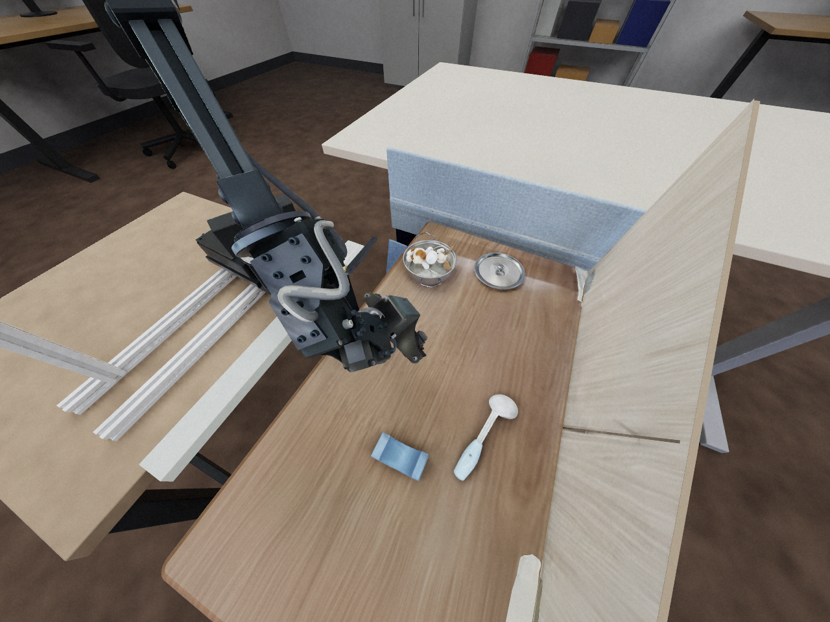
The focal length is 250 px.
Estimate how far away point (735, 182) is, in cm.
22.3
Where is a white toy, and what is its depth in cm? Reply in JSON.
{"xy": [423, 260], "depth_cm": 49.5}
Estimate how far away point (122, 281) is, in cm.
49.7
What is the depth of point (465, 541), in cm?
28.2
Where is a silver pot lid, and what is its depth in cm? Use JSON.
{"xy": [495, 267], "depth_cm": 50.6}
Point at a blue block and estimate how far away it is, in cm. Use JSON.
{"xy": [387, 451], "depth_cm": 31.2}
